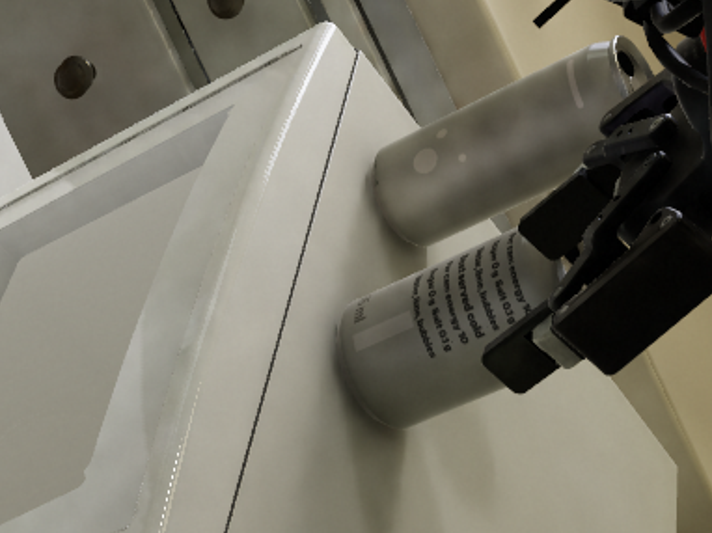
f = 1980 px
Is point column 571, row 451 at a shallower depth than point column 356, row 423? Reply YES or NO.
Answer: NO
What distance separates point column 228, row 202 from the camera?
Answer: about 93.4 cm
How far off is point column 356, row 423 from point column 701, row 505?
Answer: about 73.3 cm
